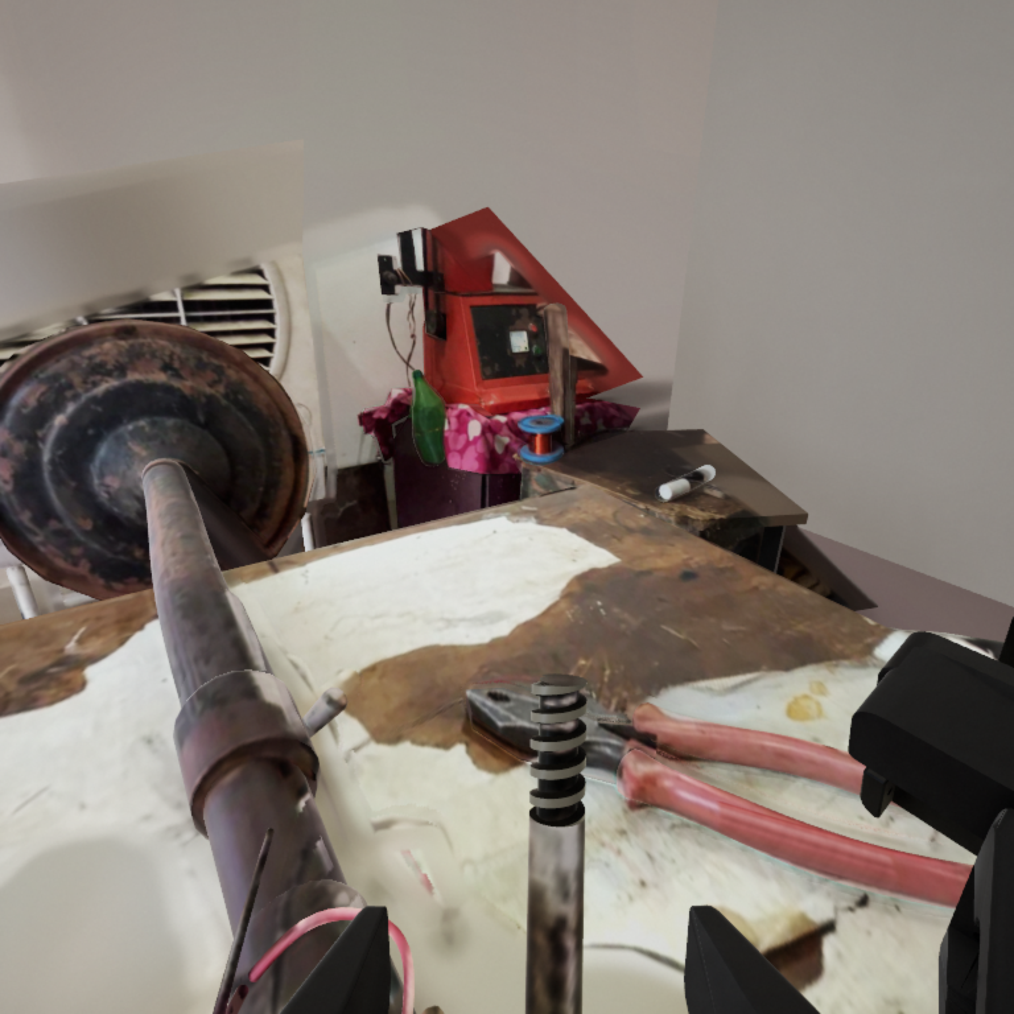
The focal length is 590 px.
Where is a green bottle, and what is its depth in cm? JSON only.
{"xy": [432, 425], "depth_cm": 189.4}
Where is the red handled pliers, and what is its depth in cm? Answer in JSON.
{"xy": [827, 849], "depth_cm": 24.1}
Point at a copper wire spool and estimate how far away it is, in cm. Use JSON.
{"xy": [540, 448], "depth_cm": 183.7}
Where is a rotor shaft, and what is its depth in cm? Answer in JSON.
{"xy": [555, 823], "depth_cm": 8.5}
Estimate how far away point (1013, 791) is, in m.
0.102
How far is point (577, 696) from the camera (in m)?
0.088
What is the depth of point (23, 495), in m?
0.733
